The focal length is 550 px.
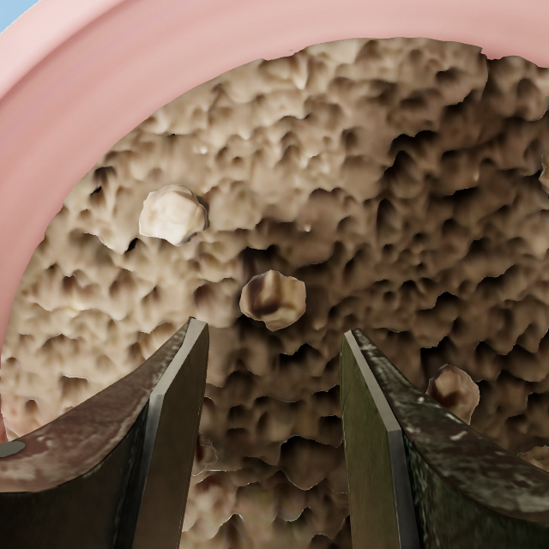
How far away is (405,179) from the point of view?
0.179 meters

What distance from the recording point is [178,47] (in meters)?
0.153

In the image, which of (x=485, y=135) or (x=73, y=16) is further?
(x=485, y=135)

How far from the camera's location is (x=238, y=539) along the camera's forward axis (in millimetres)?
194

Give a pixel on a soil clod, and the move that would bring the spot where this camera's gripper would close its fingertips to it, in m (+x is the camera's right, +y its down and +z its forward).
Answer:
[267,302], offset (-0.002, -0.004, 0.022)

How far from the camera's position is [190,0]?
0.457 feet

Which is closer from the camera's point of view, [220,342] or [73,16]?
[73,16]

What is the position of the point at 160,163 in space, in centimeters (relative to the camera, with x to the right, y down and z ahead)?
(-3.7, -3.6, 17.7)

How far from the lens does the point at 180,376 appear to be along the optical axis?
0.106 meters

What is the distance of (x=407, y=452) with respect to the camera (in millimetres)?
84

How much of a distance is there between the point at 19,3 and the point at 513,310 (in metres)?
0.246

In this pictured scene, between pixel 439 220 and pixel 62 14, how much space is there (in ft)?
0.406

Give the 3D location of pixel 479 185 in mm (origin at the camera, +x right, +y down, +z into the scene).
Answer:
(67, -29, 178)

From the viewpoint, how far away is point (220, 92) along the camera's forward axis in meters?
0.177

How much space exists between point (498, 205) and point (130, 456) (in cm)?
14.3

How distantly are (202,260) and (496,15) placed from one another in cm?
11.5

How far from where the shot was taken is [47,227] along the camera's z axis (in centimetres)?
18.1

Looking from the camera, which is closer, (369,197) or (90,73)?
(90,73)
